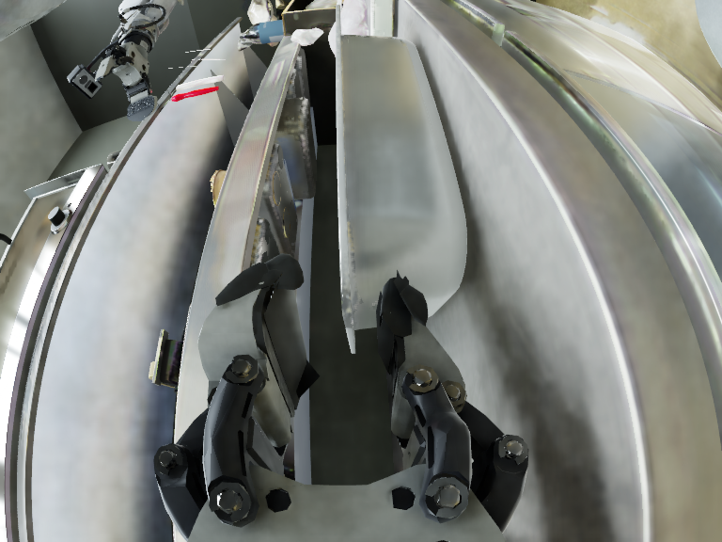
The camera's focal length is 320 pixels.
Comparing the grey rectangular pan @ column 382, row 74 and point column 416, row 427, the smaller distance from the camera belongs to point column 416, row 427.
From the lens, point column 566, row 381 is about 81 mm away.
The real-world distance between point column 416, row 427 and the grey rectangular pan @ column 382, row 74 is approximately 205 mm.
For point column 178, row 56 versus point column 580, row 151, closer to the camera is point column 580, row 151.
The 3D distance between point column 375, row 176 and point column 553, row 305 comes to 103 mm.
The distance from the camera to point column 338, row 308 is 794 mm.
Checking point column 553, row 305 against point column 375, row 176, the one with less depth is point column 553, row 305.
